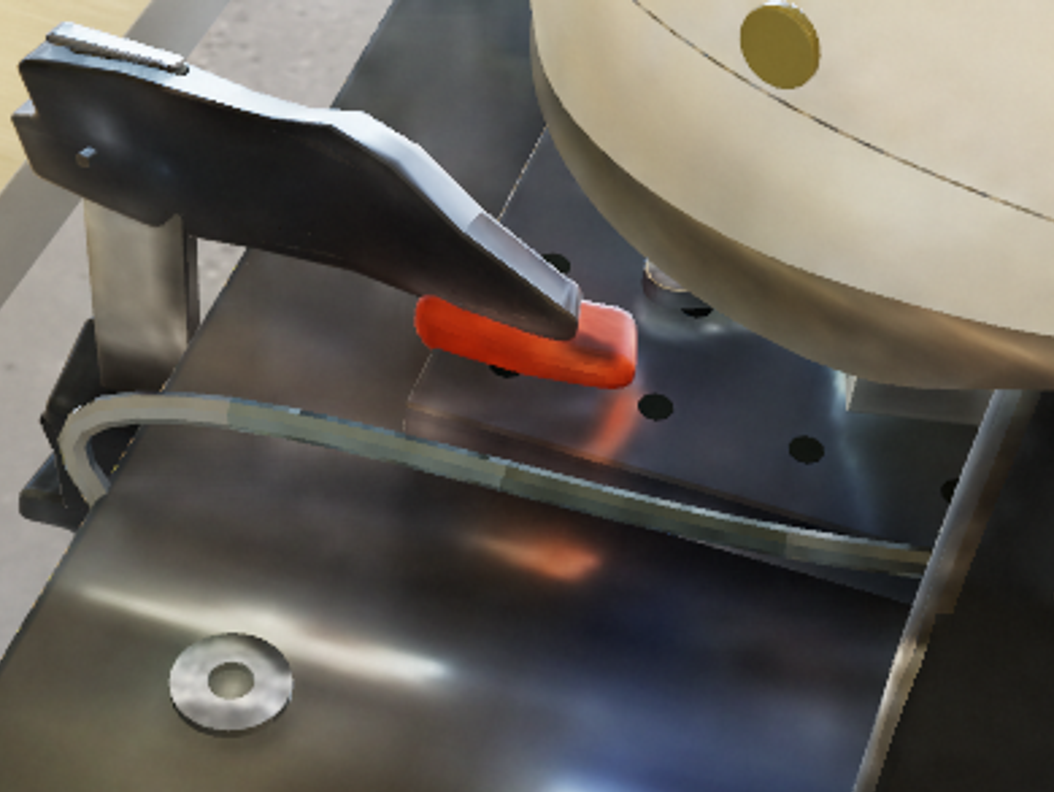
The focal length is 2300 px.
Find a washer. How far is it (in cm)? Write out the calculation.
Location: (233, 712)
Endpoints: (170, 685), (291, 685)
Size in the image = 291 - 170 = 121 px
Real size ~ 1.8 cm
Depth = focal length * real size / size in the image = 2300 * 1.8 / 121 = 34.2 cm
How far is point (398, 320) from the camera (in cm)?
39.9
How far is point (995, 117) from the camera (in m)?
0.15
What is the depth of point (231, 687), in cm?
34.4
